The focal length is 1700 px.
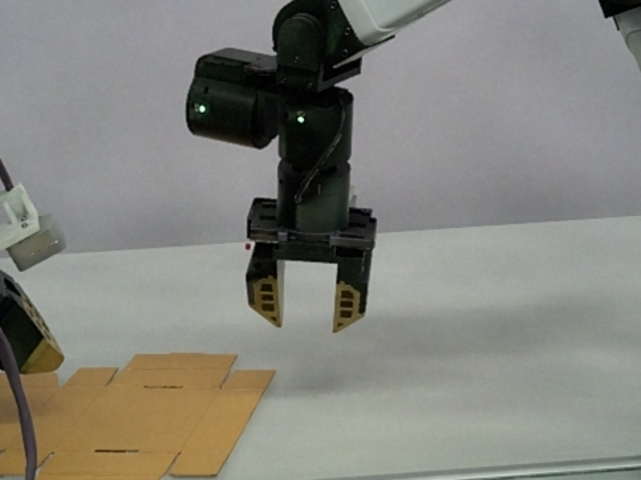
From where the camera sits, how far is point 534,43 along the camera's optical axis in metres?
1.92

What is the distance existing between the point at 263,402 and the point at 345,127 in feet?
0.84

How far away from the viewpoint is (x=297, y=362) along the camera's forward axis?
1.50 metres

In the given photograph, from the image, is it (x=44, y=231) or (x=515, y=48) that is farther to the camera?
(x=515, y=48)

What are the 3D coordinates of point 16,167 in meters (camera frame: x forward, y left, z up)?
(1.921, 0.343, 0.082)

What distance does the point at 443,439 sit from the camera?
4.283 ft

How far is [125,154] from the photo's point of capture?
1926 mm

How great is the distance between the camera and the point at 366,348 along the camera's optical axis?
1.53 metres

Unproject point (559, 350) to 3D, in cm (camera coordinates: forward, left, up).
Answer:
(149.2, -21.0, -9.7)

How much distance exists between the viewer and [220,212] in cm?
195.0

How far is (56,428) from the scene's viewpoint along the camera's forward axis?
4.477 feet

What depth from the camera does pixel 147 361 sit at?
59.68 inches

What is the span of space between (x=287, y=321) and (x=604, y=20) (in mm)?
571

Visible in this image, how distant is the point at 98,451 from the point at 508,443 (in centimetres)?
31.6

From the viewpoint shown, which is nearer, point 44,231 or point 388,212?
point 44,231

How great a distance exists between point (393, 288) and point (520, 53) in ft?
1.23
